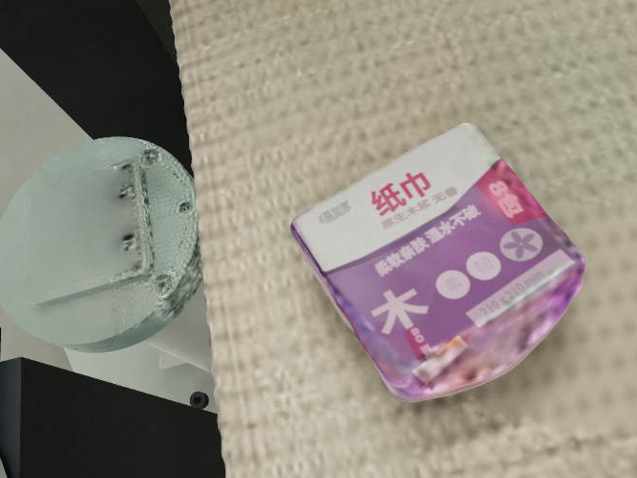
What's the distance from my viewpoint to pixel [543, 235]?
roughly 0.183 metres
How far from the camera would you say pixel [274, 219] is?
roughly 0.252 metres
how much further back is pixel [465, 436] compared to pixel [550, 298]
roughly 0.027 metres
